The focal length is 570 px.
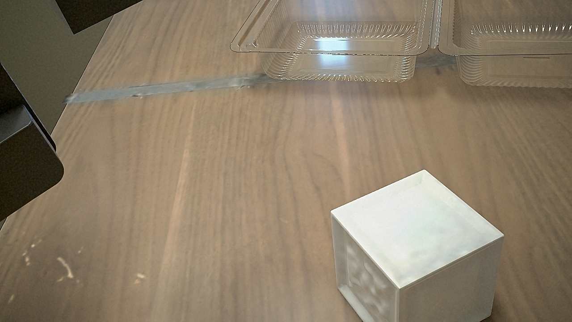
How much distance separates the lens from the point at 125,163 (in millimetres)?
394

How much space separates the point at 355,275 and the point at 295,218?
0.257 feet

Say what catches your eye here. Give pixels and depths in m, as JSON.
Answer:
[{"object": "white cube", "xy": [421, 269], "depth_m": 0.224}]

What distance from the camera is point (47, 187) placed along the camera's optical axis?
15.3 centimetres

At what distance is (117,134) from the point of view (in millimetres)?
424

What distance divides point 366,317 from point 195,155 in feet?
0.58

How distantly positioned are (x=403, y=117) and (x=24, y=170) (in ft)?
0.97

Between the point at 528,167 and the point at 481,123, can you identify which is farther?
the point at 481,123

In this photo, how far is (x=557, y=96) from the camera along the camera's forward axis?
0.40 meters

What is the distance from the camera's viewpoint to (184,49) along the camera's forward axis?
0.53m

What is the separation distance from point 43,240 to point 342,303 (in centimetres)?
18.5

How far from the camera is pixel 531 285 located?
0.28 metres

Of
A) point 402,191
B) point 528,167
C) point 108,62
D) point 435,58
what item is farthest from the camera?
point 108,62

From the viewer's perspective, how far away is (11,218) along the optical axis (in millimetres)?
360

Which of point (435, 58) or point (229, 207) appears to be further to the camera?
point (435, 58)

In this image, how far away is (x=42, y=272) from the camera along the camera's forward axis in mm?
320

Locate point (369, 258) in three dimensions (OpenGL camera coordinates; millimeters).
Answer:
(35, -41, -240)

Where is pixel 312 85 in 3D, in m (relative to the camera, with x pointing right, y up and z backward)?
(0.021, 0.059, -0.448)
